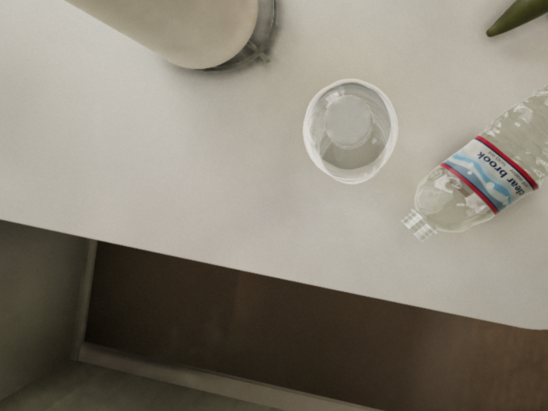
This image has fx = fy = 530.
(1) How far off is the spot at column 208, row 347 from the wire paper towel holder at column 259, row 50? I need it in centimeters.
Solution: 95.3 cm
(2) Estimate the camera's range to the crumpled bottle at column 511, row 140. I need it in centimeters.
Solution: 42.9 cm
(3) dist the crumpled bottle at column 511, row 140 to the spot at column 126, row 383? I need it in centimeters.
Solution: 109.2 cm
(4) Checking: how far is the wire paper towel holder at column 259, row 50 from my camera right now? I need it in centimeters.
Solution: 48.7 cm
